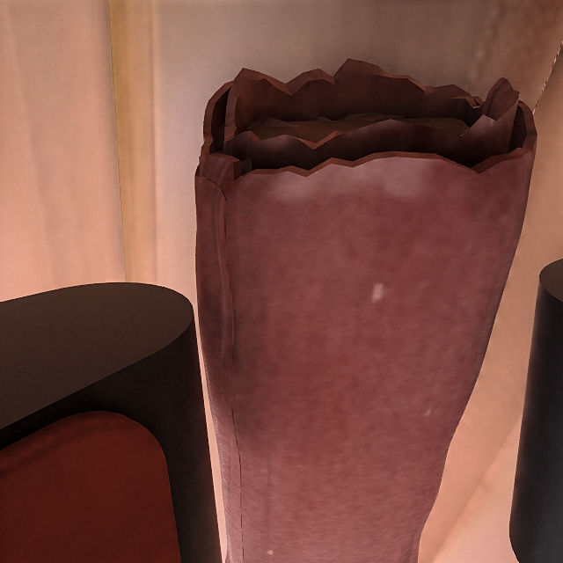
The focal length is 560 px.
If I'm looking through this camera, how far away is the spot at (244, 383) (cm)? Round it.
Looks like 7 centimeters.
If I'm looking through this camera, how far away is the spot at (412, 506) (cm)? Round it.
Looks like 9 centimeters.
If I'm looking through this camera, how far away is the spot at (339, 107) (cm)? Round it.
Looks like 6 centimeters.
